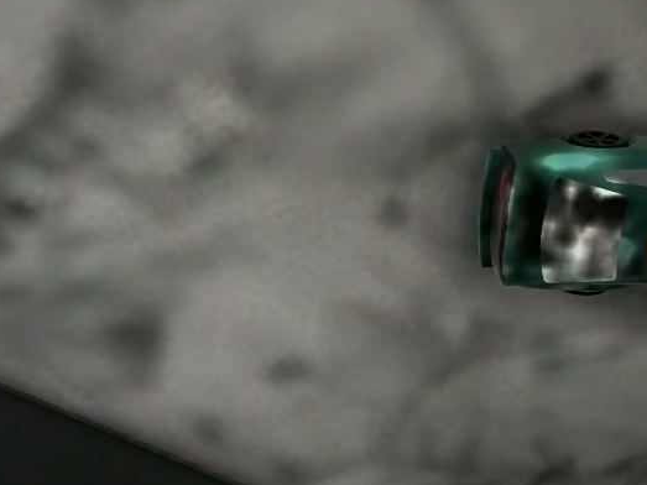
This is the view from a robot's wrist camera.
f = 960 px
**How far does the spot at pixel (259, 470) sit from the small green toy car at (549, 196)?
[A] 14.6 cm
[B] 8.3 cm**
B

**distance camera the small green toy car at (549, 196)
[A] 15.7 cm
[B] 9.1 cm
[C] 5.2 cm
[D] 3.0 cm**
A

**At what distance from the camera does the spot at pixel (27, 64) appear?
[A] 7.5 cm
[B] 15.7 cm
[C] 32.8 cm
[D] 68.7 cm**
B

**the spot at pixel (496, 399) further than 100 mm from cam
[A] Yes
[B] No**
A

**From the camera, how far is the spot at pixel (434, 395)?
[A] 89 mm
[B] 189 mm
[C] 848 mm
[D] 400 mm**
B

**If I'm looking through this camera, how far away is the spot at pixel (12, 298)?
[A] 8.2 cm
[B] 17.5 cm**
B

